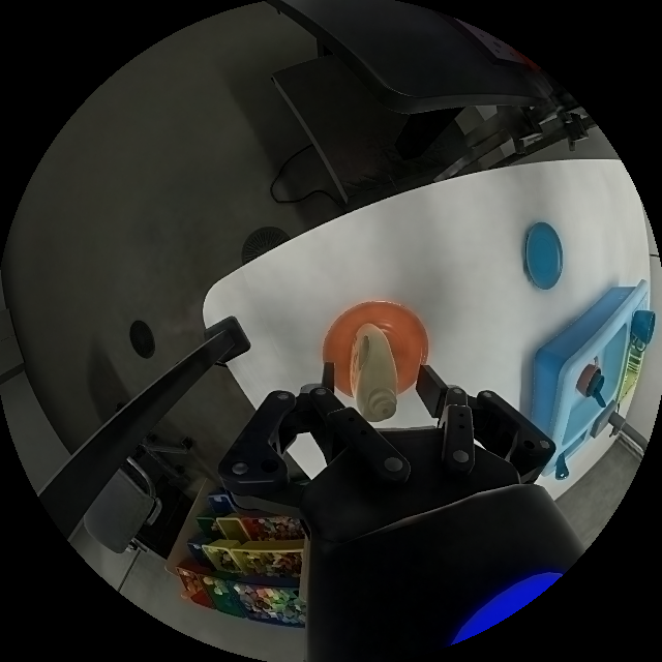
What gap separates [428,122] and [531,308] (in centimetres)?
46.9

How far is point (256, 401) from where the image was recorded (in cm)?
29.3

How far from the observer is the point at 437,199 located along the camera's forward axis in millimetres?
218

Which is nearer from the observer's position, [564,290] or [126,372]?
[564,290]

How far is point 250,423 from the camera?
85 mm

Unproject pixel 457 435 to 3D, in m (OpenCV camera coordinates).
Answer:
(0.049, 0.040, 0.074)

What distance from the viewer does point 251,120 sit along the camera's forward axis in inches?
26.80

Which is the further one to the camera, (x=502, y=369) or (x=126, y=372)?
(x=126, y=372)

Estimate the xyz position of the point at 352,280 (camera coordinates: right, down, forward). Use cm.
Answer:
(2.3, -5.4, 24.7)

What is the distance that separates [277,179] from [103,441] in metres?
0.970

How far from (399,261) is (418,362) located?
0.366 ft

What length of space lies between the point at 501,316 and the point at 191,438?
1565mm

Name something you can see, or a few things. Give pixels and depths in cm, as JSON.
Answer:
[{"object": "chair", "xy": [131, 494], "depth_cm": 68.4}, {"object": "blue plate", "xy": [542, 252], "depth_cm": 22.2}]

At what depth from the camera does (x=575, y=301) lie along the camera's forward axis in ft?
0.796

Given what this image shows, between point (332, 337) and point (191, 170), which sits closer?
point (332, 337)

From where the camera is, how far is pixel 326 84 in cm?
48.5

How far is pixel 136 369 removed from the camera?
3.373 feet

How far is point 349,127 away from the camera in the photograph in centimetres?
54.7
